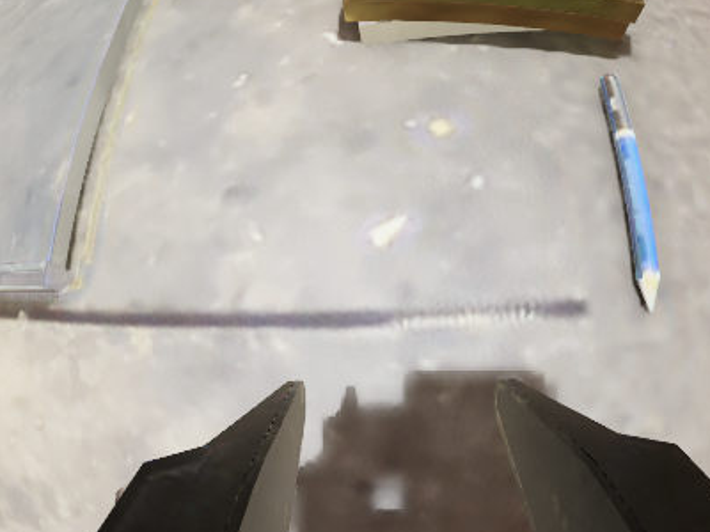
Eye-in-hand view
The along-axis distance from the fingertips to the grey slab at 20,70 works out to 12.6 centimeters.
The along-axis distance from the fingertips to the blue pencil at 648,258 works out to 5.5 centimeters.
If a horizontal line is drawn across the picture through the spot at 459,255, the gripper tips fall below it.
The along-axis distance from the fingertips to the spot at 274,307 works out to 6.8 centimeters.
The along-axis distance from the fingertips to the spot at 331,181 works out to 8.6 centimeters.
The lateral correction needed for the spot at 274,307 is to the left.
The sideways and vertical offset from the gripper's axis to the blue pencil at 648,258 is 8.6 centimeters right and 1.2 centimeters up.
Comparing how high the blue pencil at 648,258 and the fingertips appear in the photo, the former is higher.
